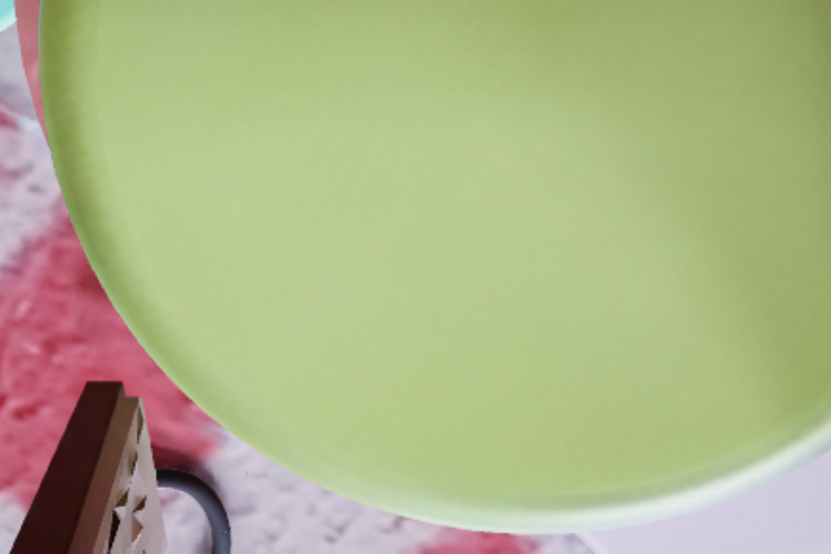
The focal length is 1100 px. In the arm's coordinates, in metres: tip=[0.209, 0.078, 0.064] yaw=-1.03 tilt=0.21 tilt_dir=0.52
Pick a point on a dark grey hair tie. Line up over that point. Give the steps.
Dark grey hair tie: at (220, 532)
Spot straight below the gripper: (520, 428)
Offset right in the picture ≈ -0.057 m
Offset up in the picture ≈ -0.099 m
Picture right, in the arm's axes = (cos(yaw), sin(yaw)) = (cos(-1.03), sin(-1.03)) = (0.515, -0.857)
Picture up, in the arm's axes = (-sin(yaw), cos(yaw)) = (0.857, 0.515)
Move = offset right · picture right + offset up · picture up = -0.057 · (0.515, -0.857) + (-0.099) · (0.857, 0.515) = (-0.114, -0.002) m
New position = tip + move = (0.209, 0.078) + (-0.114, -0.002) = (0.095, 0.076) m
Length of the move = √((-0.114)² + (-0.002)²) = 0.114 m
Lined up to begin with (within 0.02 m)? 0.114 ≥ 0.02, so no
